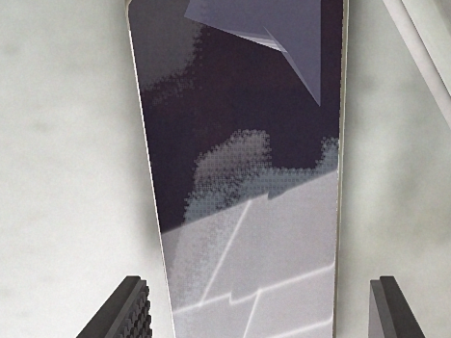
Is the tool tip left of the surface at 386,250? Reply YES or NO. YES
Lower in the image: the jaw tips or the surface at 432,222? the jaw tips
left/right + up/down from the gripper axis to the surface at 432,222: 2.2 inches to the right / 0.8 inches up
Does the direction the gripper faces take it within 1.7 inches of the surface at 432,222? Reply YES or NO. NO
